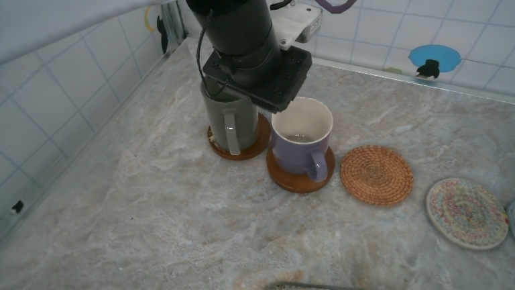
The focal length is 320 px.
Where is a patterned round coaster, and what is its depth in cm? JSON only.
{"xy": [453, 213], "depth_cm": 44.1}
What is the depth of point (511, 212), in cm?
43.9
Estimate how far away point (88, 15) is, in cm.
12.1
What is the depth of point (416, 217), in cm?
44.8
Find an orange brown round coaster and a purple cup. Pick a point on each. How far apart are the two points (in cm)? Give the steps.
Orange brown round coaster: pixel (367, 180), depth ~ 48.2 cm
Purple cup: pixel (301, 119), depth ~ 49.9 cm
Gap across the image ~ 13.5 cm
Depth gap = 49.9 - 48.2 = 1.7 cm
Total distance = sqrt(gap across the image**2 + depth gap**2) = sqrt(13.5**2 + 1.7**2) = 13.6 cm
